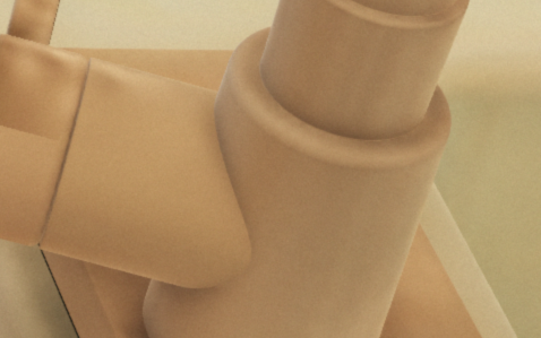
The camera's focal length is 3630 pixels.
> Depth of the surface at (475, 65) from the viewer?
A: 55 cm
B: 101 cm
A
> Please tell me the depth of the toy faucet spout near (325, 100) as seen from the camera.
A: 64 cm
B: 29 cm
C: 43 cm
C
> the surface at (54, 78) vs the surface at (512, 68), which is further away
A: the surface at (54, 78)
B: the surface at (512, 68)
B
> What is the distance between the surface at (498, 129) and the toy faucet spout near (325, 100), measured point to point?
A: 3 cm
B: 2 cm
C: 12 cm
D: 6 cm
C
> does the surface at (118, 328) sit further than 100 cm away from the lens
A: Yes
B: No
B
> Can you tell if the surface at (234, 277) is more than 70 cm away from the camera?
A: No
B: Yes
A
> Which is nearer to the camera, would you say: the surface at (498, 129) or the surface at (268, 191)?
A: the surface at (268, 191)
B: the surface at (498, 129)
A
> In three-dimensional space, how far apart are the surface at (268, 191) and the surface at (54, 78)? Roughly is fine.
3 cm.
